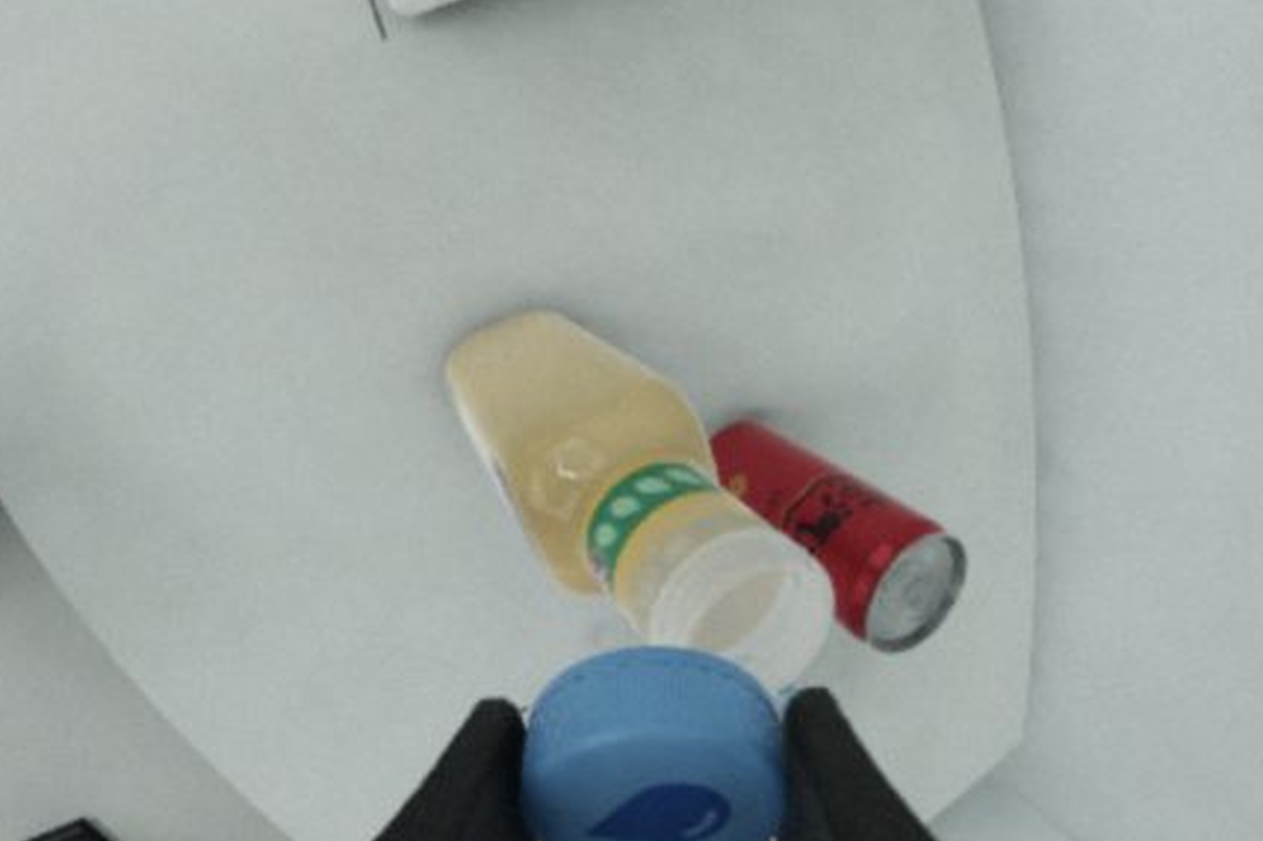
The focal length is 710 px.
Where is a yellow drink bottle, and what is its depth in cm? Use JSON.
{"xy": [612, 470], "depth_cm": 18.4}
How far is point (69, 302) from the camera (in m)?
0.219
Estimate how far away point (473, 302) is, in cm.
29.9
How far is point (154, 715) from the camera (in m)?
0.312
